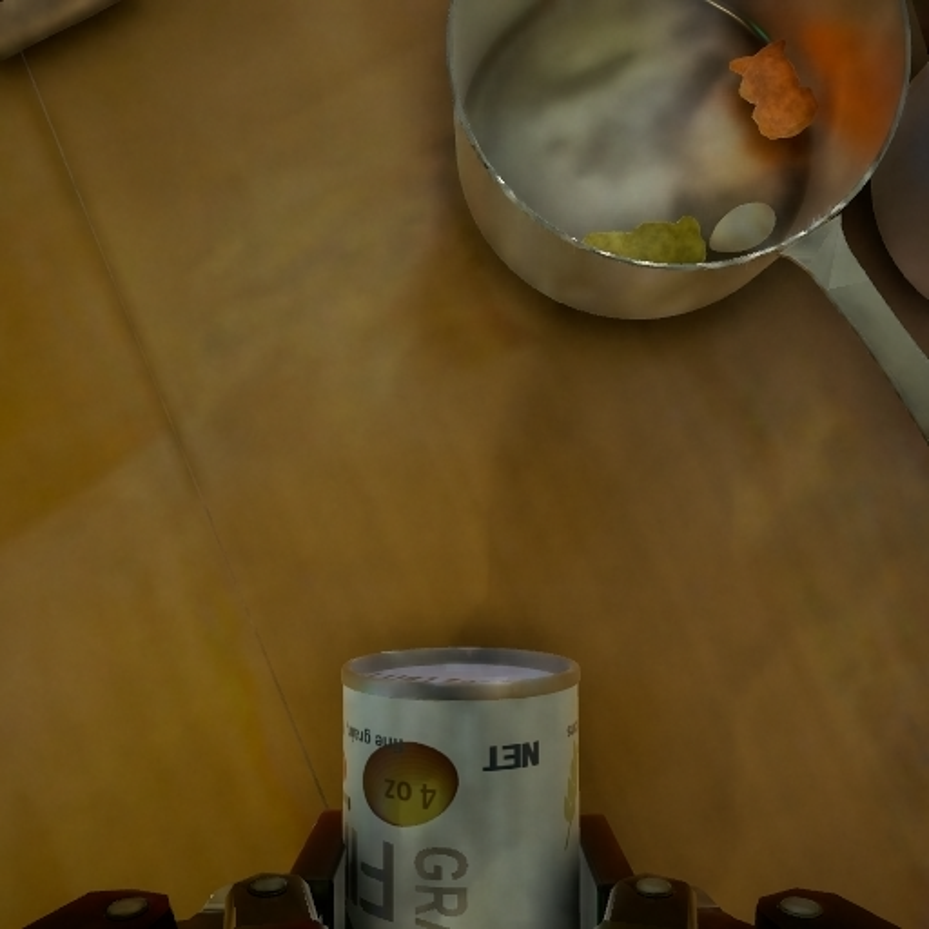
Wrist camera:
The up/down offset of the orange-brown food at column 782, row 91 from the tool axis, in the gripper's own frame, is 157 millimetres up.
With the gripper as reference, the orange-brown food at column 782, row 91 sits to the right.
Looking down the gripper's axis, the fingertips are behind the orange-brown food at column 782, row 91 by 15 millimetres.
